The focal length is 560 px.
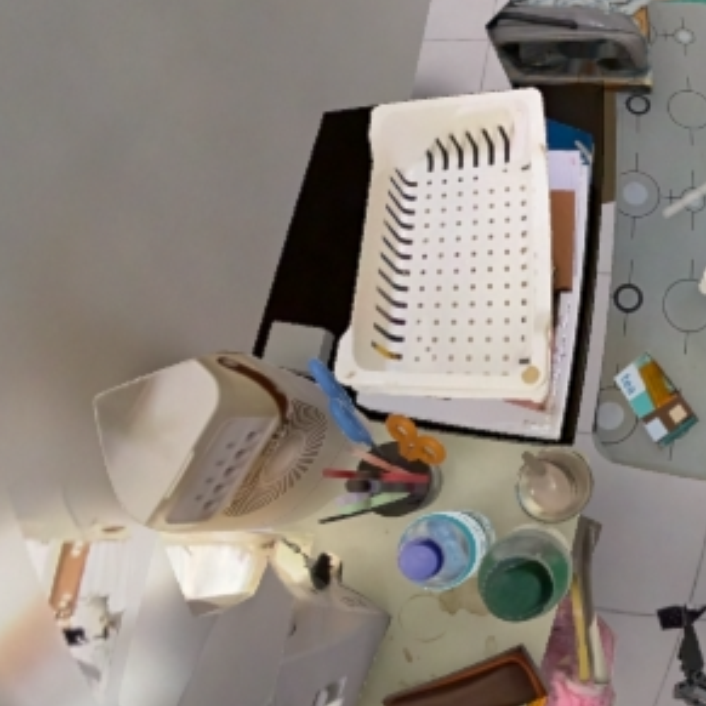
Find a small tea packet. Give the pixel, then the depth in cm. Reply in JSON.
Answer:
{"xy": [653, 394], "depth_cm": 58.8}

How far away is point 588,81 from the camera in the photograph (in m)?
0.683

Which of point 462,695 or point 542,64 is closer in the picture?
point 462,695

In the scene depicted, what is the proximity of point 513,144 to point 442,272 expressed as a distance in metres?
0.163

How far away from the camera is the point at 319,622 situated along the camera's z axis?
48.1cm

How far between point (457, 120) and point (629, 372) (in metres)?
0.354

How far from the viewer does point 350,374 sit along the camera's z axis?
19.26 inches

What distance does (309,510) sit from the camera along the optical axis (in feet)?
2.105

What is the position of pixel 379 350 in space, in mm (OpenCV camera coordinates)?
(26, -2, 551)

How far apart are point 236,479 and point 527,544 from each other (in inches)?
9.97

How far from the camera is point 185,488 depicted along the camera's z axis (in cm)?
50.2

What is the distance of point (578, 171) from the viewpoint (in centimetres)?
59.1

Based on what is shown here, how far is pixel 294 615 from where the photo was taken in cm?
44.3

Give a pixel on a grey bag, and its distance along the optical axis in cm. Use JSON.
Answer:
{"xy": [595, 30], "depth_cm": 69.5}

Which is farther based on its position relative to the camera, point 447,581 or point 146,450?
point 146,450

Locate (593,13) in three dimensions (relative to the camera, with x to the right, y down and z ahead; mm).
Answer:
(392, -511, 702)

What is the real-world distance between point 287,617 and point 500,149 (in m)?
0.517

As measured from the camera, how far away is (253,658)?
0.485m

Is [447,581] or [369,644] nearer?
[447,581]
